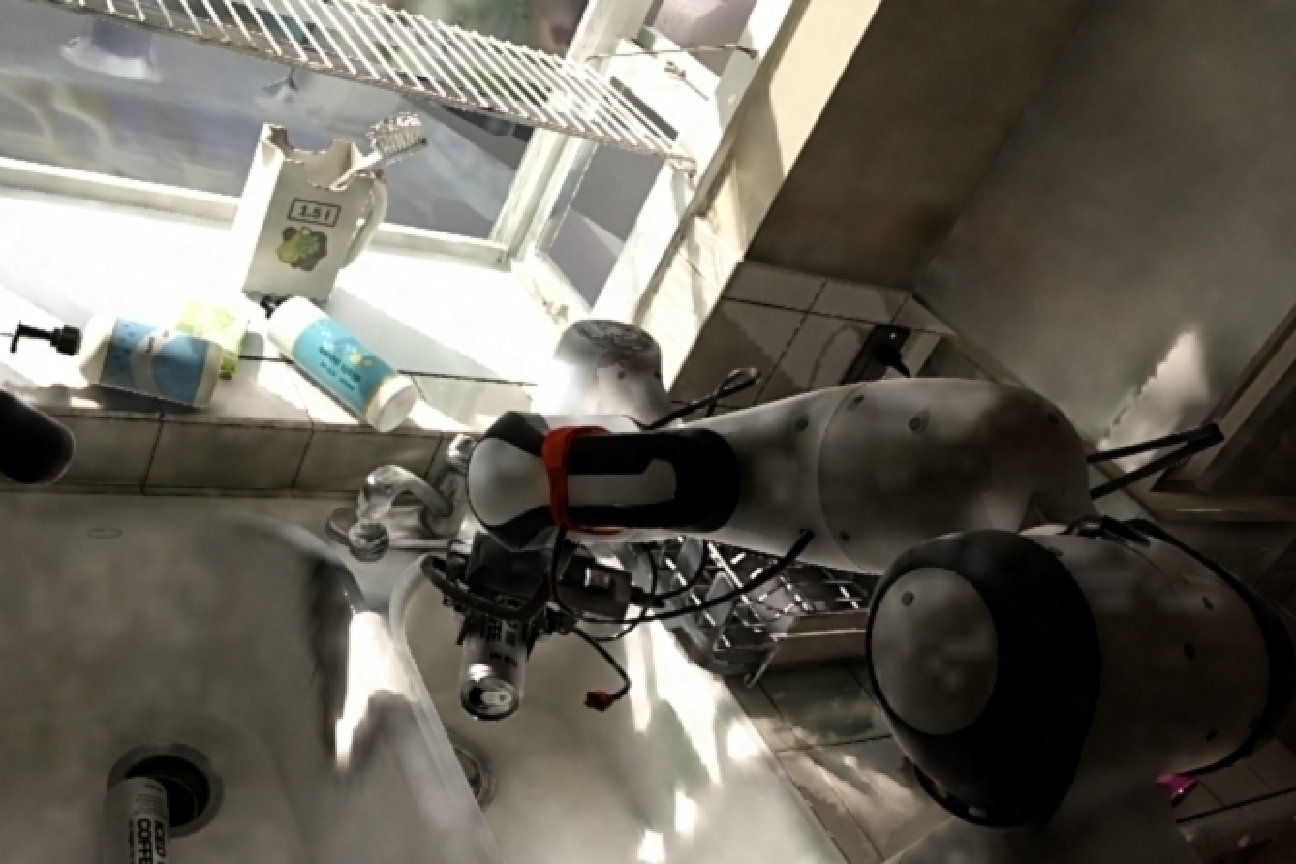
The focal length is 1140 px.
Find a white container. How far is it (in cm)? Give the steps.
Location: (310, 246)
Endpoints: (286, 297), (333, 139)
Apparent span = sqrt((333 - 286)**2 + (297 - 139)**2) = 165 px
True span ~ 19.8 cm
Distance = focal length * true span / apparent span = 1140 * 19.8 / 165 = 136.8 cm
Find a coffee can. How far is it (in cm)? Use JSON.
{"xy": [138, 861], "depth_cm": 102.4}
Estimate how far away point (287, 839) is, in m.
1.155
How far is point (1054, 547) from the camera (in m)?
0.491
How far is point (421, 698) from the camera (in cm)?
104.9
